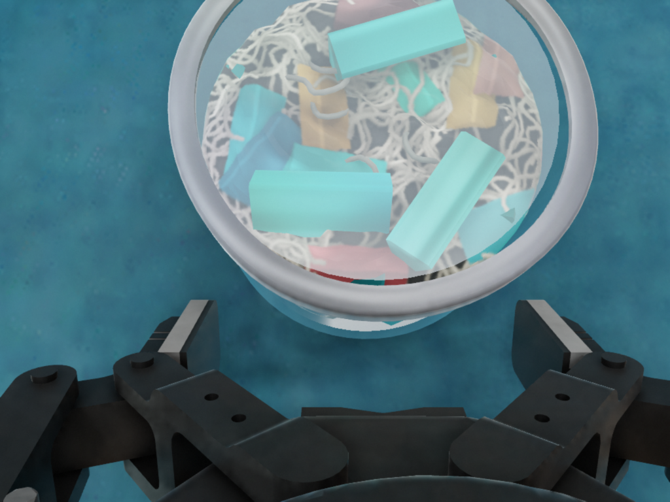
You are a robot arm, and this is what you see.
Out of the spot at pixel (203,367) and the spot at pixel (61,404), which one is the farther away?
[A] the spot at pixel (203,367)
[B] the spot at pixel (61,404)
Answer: A
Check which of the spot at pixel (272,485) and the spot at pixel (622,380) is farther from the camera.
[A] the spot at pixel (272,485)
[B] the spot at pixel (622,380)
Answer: B
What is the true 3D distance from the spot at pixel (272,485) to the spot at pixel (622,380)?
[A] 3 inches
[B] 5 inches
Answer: A
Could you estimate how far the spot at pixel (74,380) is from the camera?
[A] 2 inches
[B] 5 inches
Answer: B
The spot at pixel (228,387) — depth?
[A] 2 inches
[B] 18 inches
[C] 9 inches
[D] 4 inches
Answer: D
